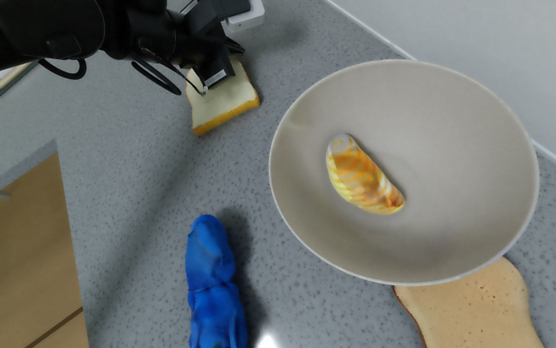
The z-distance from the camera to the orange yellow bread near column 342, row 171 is 25.5 centimeters.
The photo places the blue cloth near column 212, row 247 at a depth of 25.4 centimeters.
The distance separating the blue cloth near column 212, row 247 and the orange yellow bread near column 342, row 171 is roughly 15.2 centimeters.
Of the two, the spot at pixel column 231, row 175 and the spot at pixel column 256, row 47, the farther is the spot at pixel column 256, row 47.
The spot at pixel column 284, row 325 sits 26.2 centimeters from the camera.
